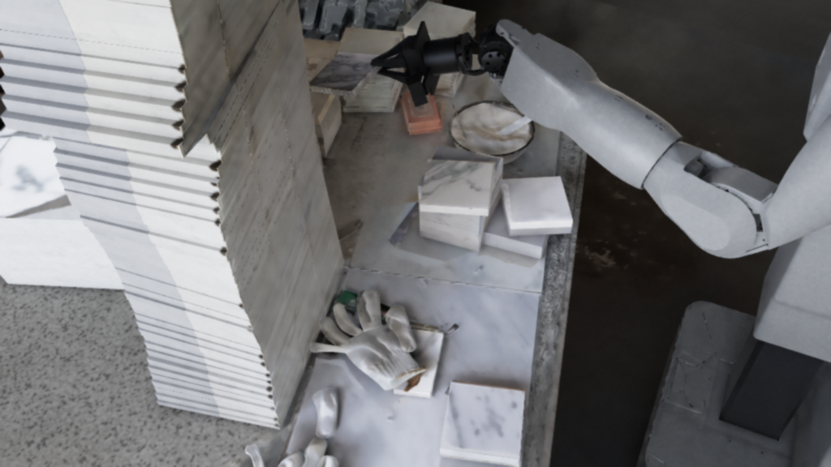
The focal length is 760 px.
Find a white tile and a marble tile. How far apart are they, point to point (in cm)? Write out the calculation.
White tile: pixel (548, 199), depth ≈ 120.6 cm
Marble tile: pixel (452, 180), depth ≈ 114.0 cm
Difference in the image plane ≈ 15.7 cm
Depth difference = 120.6 - 114.0 = 6.6 cm
Distance = √(difference in the image plane² + depth difference²) = √(15.7² + 6.6²) = 17.0 cm
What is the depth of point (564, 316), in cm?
113.5
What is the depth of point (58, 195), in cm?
108.7
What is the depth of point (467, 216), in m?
1.163
